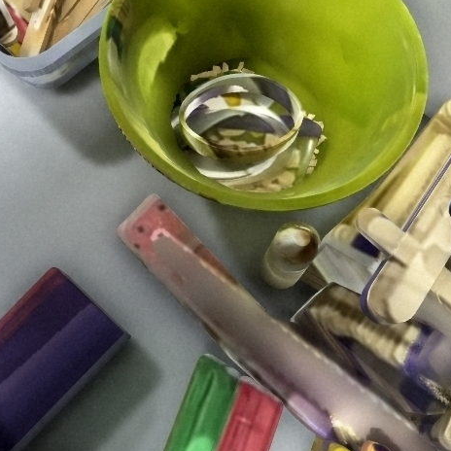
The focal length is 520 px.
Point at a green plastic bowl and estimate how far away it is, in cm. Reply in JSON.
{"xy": [269, 21], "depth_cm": 26.1}
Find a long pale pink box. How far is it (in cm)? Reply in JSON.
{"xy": [338, 414], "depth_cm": 20.8}
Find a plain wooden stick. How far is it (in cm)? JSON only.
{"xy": [43, 30], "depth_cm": 23.6}
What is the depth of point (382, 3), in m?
0.23
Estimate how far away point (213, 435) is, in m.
0.19
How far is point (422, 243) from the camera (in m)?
0.16
